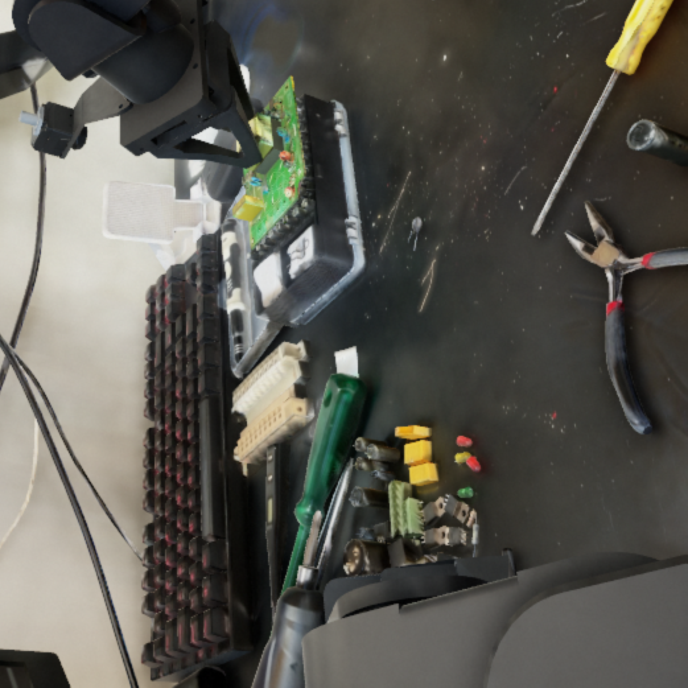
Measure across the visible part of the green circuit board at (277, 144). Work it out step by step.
Actual span ≈ 12.0 cm
Edge pixels: (260, 242), (290, 75)
Apparent span = √((290 - 260)² + (242 - 75)²) = 170 px
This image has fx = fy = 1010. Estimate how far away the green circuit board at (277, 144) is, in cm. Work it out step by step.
Depth = focal length × actual span / apparent span = 1010 × 12.0 / 170 = 71.3 cm
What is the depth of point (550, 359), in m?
0.525
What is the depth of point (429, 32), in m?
0.700
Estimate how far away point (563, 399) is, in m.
0.511
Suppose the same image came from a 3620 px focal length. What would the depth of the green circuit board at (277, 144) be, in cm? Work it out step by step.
Depth = focal length × actual span / apparent span = 3620 × 12.0 / 170 = 255.5 cm
